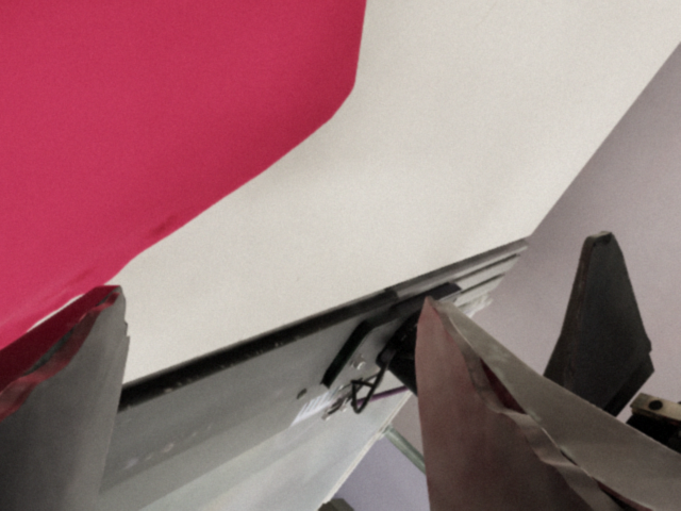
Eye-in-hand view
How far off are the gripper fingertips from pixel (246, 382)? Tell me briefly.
Distance from the fingertips to pixel (246, 382): 0.410 m.
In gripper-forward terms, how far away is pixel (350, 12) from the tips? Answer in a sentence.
The fingertips would come level with pixel (350, 12) after a forward move of 0.150 m.
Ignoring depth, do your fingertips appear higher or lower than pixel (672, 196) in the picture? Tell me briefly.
In the picture, the fingertips appear lower than pixel (672, 196).
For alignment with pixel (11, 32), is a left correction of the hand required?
Yes
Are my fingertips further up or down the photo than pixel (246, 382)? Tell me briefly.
In the photo, the fingertips appear further up.
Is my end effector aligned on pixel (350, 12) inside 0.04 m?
No
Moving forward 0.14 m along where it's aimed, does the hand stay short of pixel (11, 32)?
No
